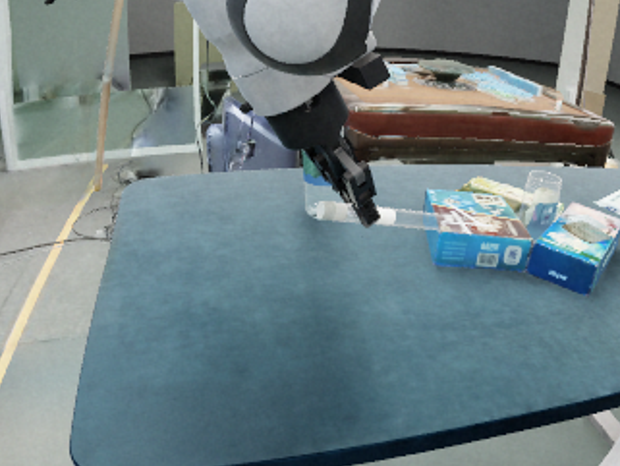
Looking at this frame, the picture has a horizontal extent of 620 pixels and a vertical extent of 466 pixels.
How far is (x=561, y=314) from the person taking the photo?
0.656 m

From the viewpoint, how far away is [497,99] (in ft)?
6.188

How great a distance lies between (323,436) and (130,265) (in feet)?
1.323

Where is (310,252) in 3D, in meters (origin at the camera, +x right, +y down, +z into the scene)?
(0.000, 0.027, 0.787)

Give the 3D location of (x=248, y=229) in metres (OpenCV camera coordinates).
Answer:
(-0.095, -0.007, 0.852)

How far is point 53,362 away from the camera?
167.0 centimetres

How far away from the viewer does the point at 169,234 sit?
2.731 ft

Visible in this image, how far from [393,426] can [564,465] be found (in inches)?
43.89

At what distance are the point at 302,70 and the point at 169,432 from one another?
0.333m

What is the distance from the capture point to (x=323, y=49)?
1.144ft

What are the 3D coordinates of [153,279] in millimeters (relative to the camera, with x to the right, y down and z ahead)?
(-208, 58, 715)

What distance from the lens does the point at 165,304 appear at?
0.663m

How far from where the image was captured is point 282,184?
1.022m

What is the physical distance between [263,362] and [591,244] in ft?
1.644

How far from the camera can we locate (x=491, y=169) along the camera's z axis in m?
1.155

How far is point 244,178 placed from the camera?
3.435 feet
